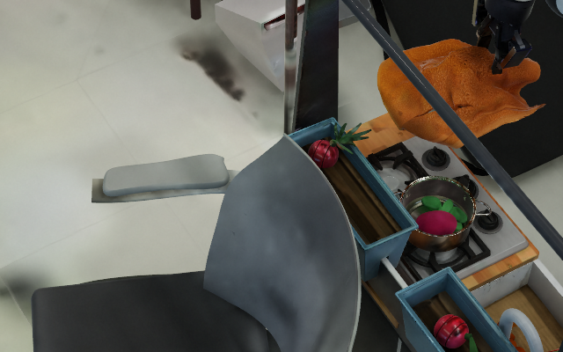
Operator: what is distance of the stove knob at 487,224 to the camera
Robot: 8.3 feet
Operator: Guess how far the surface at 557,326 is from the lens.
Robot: 8.3 feet
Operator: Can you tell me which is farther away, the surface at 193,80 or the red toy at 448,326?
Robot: the surface at 193,80
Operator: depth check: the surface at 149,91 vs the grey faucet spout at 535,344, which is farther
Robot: the surface at 149,91
